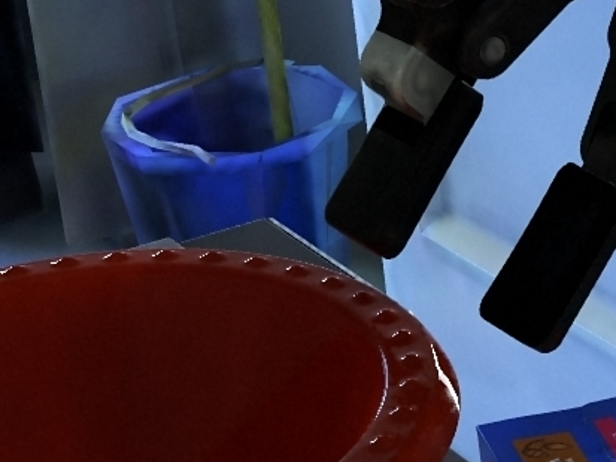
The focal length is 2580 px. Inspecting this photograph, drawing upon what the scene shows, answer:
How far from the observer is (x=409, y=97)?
1.607 feet

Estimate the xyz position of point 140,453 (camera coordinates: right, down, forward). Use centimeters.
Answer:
(-3.4, 4.6, 53.4)

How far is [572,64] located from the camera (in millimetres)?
2290

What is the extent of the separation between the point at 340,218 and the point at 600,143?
63 millimetres

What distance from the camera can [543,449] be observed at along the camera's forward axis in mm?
935

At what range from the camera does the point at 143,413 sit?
53.5cm

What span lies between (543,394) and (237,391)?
78.13 inches

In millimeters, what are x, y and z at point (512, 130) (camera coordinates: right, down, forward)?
(192, -95, 2425)

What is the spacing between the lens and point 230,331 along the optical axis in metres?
0.528

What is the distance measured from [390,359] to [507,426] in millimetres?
475

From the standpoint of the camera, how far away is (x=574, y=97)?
2.302 metres

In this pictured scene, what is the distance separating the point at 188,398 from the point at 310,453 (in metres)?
0.036

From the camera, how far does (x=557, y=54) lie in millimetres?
2309

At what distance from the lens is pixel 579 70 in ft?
7.484

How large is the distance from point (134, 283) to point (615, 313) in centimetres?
183.8

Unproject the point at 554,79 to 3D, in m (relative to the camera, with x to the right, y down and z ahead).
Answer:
(0.223, -0.137, 2.327)

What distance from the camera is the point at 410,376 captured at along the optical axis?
1.559 ft
